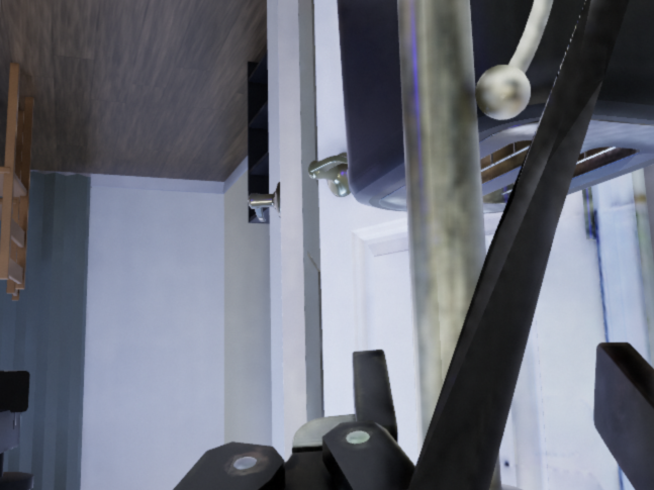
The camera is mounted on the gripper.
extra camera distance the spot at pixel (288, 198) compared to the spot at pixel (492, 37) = 32 inches
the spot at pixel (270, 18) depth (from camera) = 76 inches
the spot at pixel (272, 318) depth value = 71 inches
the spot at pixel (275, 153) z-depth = 72 inches
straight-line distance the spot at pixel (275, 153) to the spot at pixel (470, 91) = 65 inches
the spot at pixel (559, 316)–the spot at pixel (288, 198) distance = 20 inches
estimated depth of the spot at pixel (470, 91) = 8 inches
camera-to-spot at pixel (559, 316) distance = 29 inches
